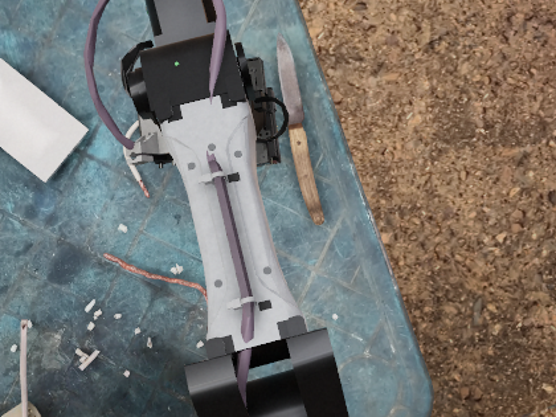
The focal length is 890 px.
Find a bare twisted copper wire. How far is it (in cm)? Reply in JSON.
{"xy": [196, 286], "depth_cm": 93.3}
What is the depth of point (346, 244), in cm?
94.9
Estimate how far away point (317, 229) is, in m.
0.949
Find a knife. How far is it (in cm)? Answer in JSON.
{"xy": [297, 140], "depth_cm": 94.4}
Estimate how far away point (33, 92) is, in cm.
93.3
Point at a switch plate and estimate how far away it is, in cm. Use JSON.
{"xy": [27, 135], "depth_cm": 92.9}
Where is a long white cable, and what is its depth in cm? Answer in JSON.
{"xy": [24, 387], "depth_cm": 87.3}
